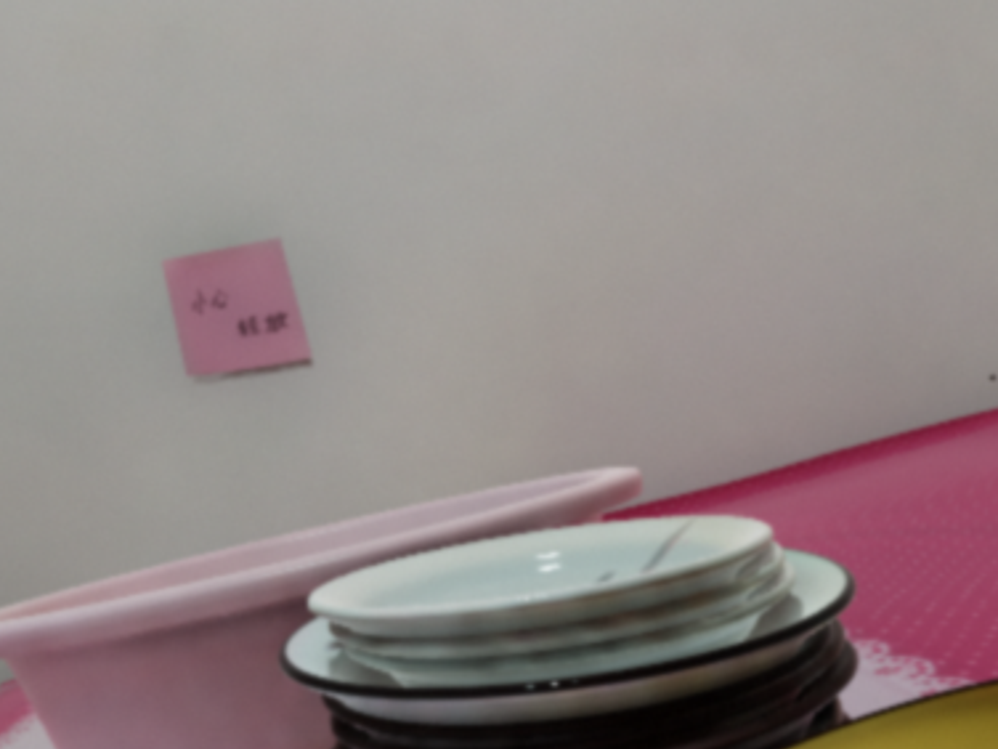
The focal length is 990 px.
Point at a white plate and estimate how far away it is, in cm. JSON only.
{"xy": [542, 580], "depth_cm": 34.7}
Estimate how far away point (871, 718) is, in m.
0.210
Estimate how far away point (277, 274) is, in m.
1.165
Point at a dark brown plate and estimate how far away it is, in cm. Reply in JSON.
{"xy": [481, 737], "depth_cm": 23.9}
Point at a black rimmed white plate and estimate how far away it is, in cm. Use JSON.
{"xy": [832, 582], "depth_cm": 29.1}
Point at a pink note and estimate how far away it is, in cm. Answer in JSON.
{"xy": [226, 317], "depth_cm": 115.4}
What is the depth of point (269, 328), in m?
1.162
